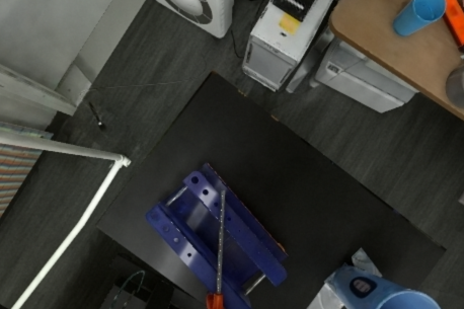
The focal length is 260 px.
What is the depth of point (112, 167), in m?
1.34
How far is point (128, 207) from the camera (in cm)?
41.9
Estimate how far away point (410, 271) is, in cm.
43.7
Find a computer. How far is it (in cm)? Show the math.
Location: (281, 37)
Endpoints: (266, 7), (314, 35)
Size in pixels = sqrt((314 - 266)**2 + (35 - 7)**2) = 56 px
Physical size ~ 21.9 cm
Distance = focal length * physical size / size in pixels = 260 * 21.9 / 56 = 101.7 cm
